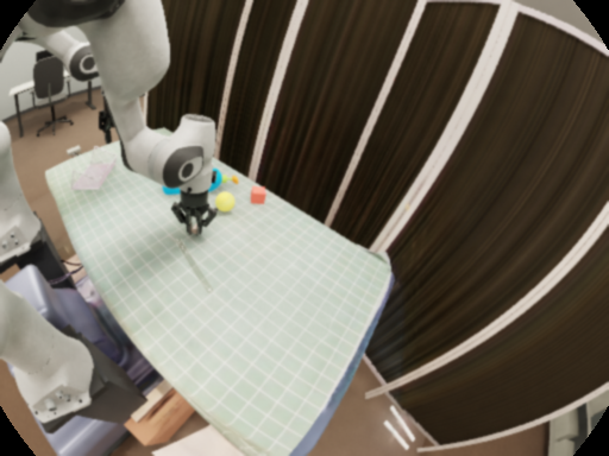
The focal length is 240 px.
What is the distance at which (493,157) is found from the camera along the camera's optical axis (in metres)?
0.536

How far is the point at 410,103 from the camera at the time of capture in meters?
0.803

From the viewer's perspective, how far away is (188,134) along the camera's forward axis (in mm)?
415

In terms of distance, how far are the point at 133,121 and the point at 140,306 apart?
409mm

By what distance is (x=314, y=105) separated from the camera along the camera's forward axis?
3.177 feet

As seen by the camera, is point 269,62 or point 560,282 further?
point 269,62

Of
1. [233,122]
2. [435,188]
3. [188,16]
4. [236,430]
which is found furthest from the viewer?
[233,122]

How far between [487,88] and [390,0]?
58.0 cm

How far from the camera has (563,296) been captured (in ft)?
1.189

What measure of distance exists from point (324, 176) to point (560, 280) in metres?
1.123

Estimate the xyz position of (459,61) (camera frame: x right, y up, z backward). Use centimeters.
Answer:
(50.9, 54.8, -54.7)

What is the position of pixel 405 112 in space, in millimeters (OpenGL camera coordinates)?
(402, 464, -839)

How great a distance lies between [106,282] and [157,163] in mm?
357

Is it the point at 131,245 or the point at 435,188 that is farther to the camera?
the point at 435,188

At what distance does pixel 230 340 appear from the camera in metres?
0.487

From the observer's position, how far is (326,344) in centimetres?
54.7

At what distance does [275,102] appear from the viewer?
36.35 inches
